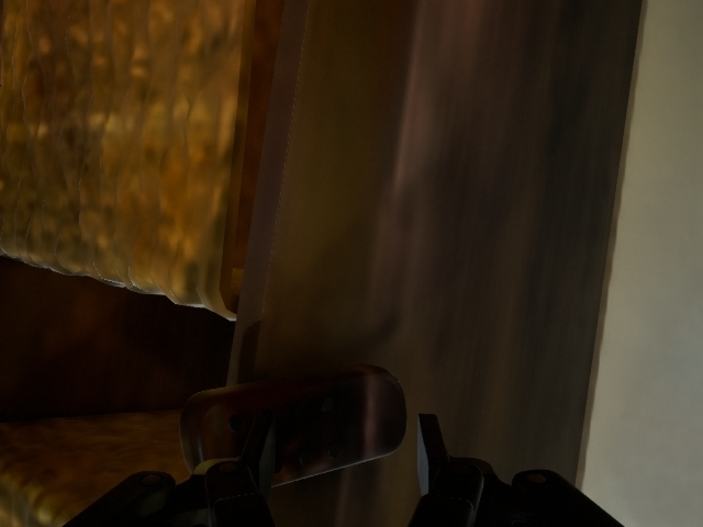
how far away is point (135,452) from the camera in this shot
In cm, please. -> 45.3
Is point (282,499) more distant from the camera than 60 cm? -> no
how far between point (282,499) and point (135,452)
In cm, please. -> 24.9
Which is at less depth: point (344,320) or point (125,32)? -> point (344,320)
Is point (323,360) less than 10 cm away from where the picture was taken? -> no
